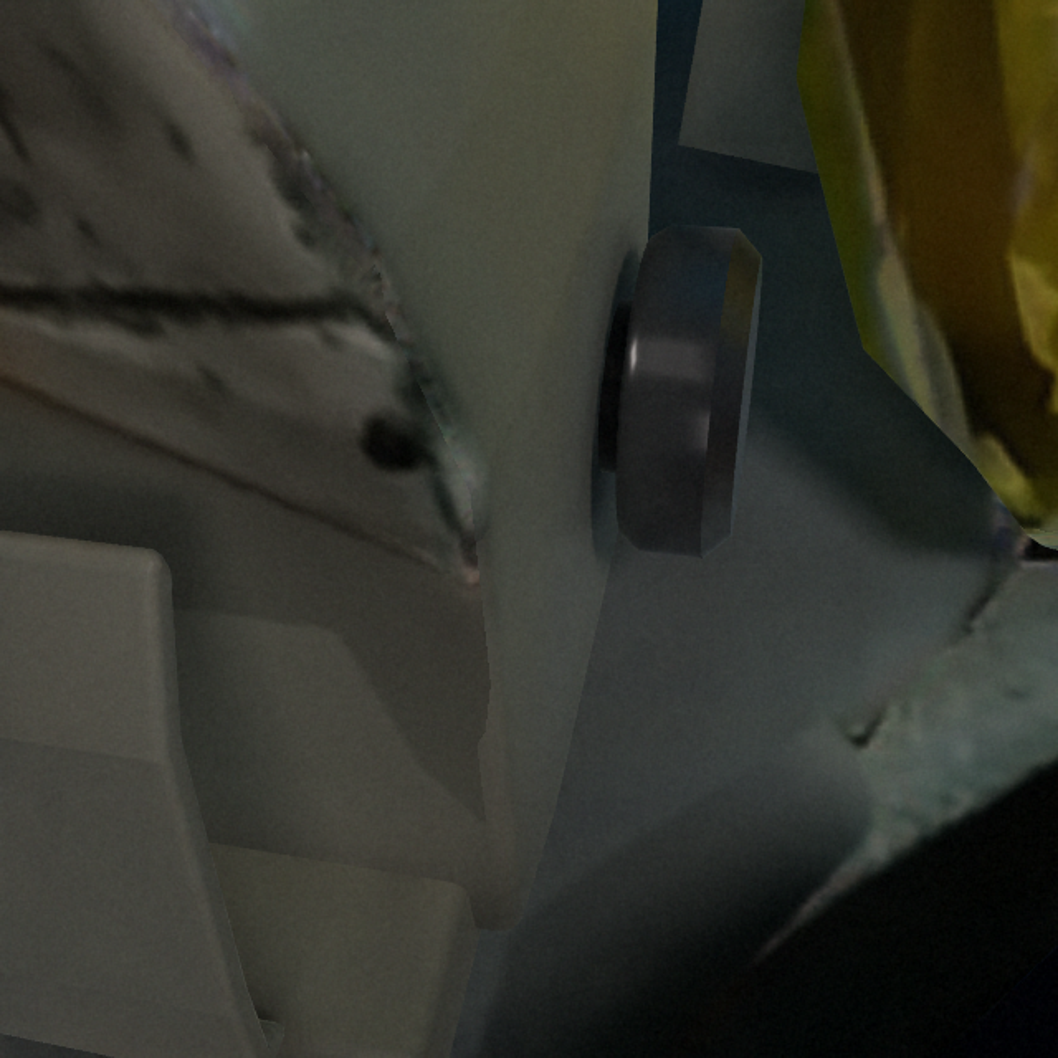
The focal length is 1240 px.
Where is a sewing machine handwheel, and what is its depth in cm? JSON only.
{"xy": [705, 290], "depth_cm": 17.5}
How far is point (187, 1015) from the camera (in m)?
0.145
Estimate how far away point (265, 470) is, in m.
0.121
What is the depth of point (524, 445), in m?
0.134
